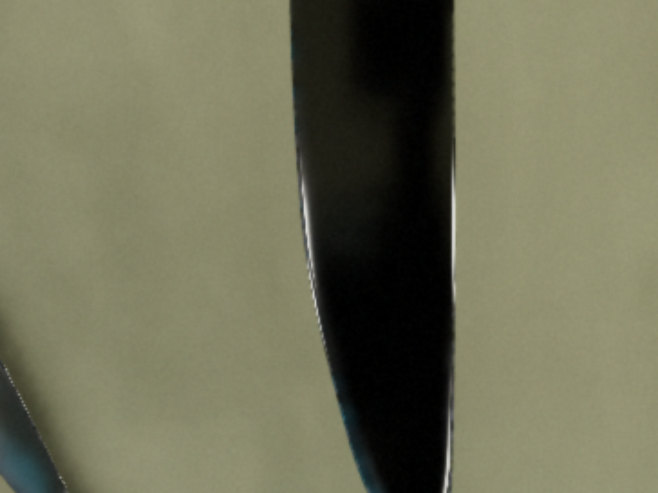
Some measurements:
Is the silver knife at [371, 316] more in the foreground than point [82, 441]? Answer: Yep.
For this photo, is point [46, 29] or point [46, 421] closer to the camera? Answer: point [46, 29]
what's the real distance the silver knife at [371, 316] to point [31, 293]
Answer in cm. Just the number. Answer: 11.1
delta depth point [570, 188] vs point [369, 2]? Answer in cm. Just the number. Answer: 6.9
Depth reading at point [96, 230]? Answer in cm. Just the number. Answer: 16.1
